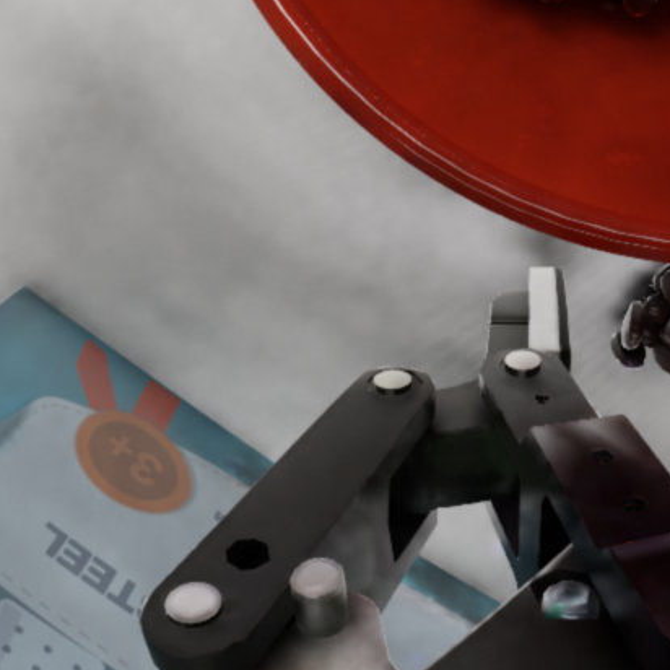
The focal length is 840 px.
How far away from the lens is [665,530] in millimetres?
77

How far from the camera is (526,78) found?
0.446 ft

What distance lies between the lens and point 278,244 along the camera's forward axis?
7.40 inches

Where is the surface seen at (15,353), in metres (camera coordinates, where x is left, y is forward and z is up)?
(0.076, 0.190, -0.006)

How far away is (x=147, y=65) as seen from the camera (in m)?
0.18

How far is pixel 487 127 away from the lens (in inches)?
4.79

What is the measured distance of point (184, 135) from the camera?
0.18 m

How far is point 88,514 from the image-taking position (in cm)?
16.7

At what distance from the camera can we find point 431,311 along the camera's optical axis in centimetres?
18.6

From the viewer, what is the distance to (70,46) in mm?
181

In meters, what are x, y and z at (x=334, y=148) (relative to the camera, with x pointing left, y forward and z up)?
(0.001, 0.176, 0.040)

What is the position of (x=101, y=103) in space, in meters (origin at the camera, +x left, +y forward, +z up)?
(0.055, 0.184, 0.052)
